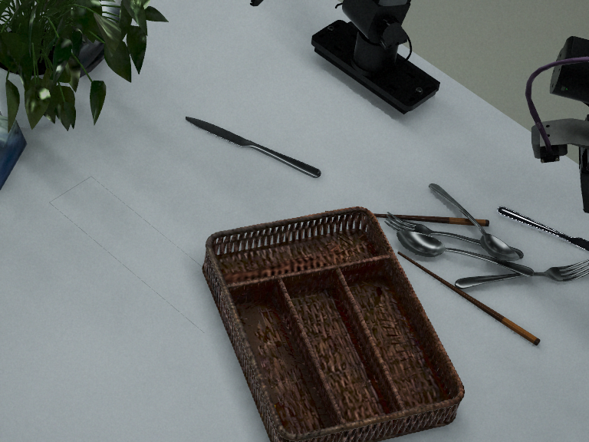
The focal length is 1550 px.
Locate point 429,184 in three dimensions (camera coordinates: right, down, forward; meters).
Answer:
(0.191, -0.051, 2.180)

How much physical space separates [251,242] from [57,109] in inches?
12.36

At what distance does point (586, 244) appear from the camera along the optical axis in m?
2.135

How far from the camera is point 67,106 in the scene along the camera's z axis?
2041 millimetres

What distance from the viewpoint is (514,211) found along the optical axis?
216.2 centimetres

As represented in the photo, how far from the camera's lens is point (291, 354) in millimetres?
1950

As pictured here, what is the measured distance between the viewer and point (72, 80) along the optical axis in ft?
6.854

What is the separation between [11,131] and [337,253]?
472 mm

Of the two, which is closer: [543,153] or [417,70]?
[543,153]

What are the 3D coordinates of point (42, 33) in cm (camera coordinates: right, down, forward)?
(-34.1, -25.4, 209.1)

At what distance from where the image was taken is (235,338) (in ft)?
6.362

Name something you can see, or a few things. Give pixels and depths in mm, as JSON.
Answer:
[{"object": "silver knife", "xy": [519, 218], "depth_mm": 2153}, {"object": "potted plant", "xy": [46, 57], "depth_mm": 2062}, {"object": "wooden chopstick", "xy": [491, 311], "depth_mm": 2030}, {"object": "brown wicker cutlery tray", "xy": [351, 365], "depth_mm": 1948}, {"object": "silver spoon", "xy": [501, 251], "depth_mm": 2099}, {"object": "silver fork", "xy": [552, 275], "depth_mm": 2088}]

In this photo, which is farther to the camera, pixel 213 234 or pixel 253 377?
pixel 213 234

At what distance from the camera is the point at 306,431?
73.74 inches

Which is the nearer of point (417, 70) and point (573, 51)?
point (573, 51)

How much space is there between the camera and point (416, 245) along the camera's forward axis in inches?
82.71

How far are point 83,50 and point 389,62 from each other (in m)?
0.443

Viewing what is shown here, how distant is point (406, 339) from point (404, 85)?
0.447 m
